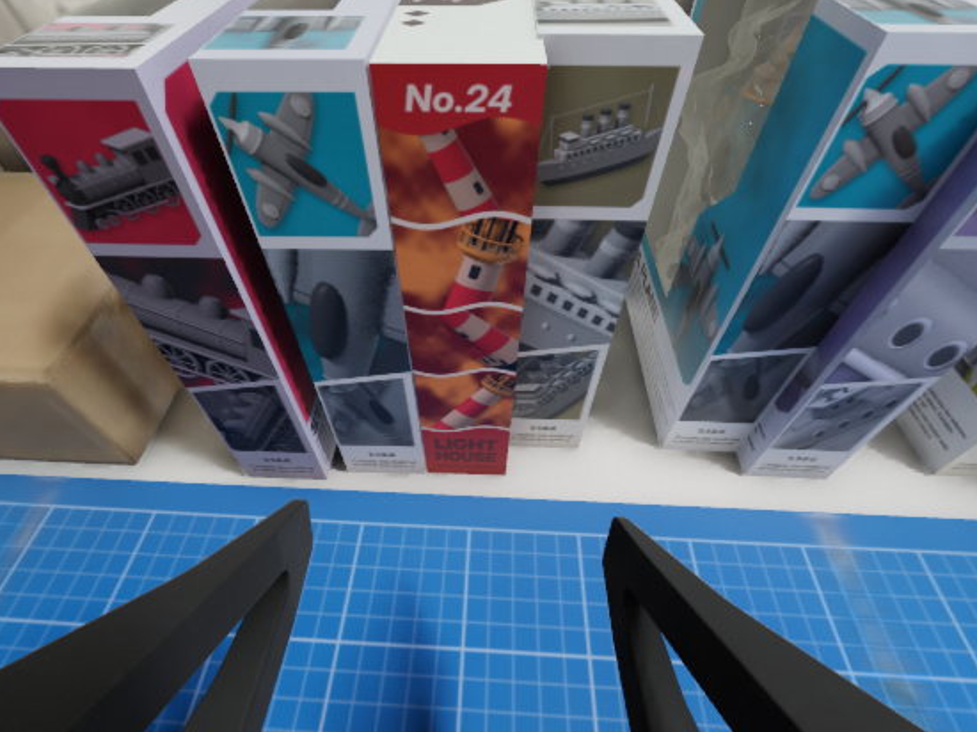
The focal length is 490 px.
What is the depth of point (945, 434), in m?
0.235
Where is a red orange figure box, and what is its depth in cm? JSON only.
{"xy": [462, 36], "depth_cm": 11.9}
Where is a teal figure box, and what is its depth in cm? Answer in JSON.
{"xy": [297, 130], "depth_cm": 11.8}
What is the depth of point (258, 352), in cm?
17.3
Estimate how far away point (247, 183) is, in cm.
12.9
